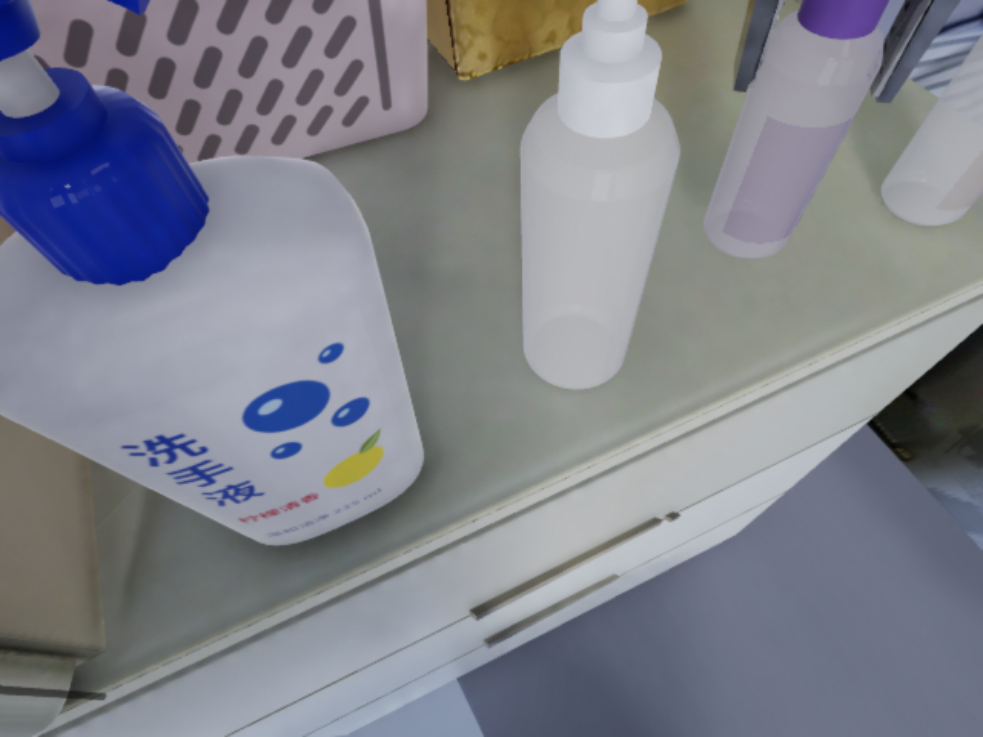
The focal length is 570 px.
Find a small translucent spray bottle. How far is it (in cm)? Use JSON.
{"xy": [800, 83], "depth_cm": 18.6}
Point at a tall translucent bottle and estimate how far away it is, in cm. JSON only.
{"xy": [601, 269], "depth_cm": 17.6}
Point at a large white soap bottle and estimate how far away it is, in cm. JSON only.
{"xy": [191, 389], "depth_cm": 12.1}
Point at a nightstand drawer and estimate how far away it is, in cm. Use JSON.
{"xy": [464, 636], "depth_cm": 45.4}
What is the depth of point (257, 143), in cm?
31.8
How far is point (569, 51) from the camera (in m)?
0.141
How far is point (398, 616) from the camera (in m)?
0.302
